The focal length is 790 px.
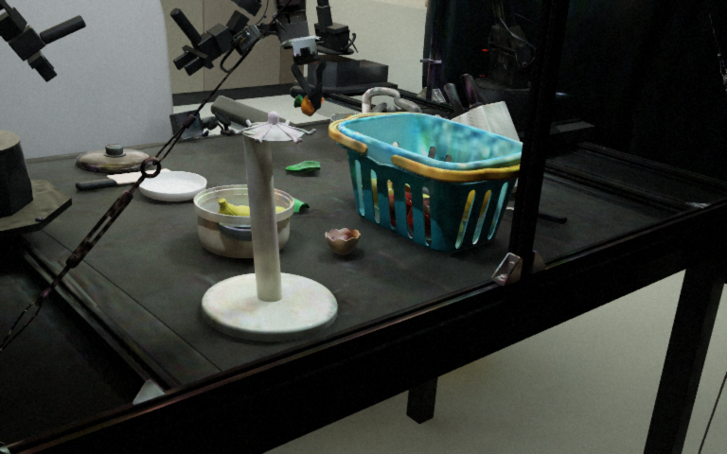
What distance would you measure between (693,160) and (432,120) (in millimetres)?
523

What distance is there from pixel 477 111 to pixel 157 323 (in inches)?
24.95

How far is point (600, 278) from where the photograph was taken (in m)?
1.017

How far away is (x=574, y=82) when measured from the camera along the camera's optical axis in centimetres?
156.8

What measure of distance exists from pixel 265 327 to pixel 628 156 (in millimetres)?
915

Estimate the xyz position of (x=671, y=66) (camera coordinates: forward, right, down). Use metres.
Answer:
(1.355, 0.527, -0.275)

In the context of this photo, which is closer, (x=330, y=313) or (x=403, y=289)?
(x=330, y=313)

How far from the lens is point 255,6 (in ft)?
5.528

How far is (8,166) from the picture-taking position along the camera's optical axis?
87.5 cm

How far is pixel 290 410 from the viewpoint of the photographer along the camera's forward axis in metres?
0.758

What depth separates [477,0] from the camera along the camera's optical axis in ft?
5.427

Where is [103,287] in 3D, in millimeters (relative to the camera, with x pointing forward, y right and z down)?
(860, -282, 65)

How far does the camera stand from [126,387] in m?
0.684

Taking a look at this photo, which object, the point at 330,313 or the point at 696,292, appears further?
the point at 696,292

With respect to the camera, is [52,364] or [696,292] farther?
[696,292]

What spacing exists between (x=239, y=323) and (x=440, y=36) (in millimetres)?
1152

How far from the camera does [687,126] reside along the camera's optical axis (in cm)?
135.7
